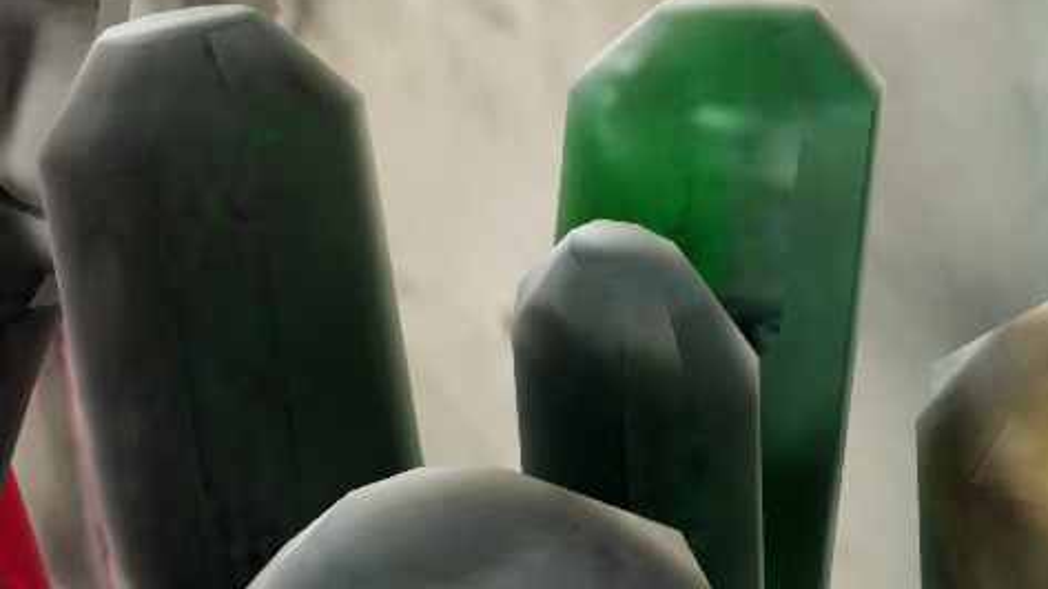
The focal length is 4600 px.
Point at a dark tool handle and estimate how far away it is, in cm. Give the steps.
Pixel: (216, 122)
Endpoints: (64, 323), (392, 268)
Size in the image = √((392 − 64)² + (323 − 268)²) = 333 px
Actual size ≈ 3.0 cm
Distance = focal length × actual size ÷ size in the image = 4600 × 3.0 ÷ 333 = 41.4 cm
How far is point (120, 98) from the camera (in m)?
0.408
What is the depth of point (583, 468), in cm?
38.4
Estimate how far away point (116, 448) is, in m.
0.412
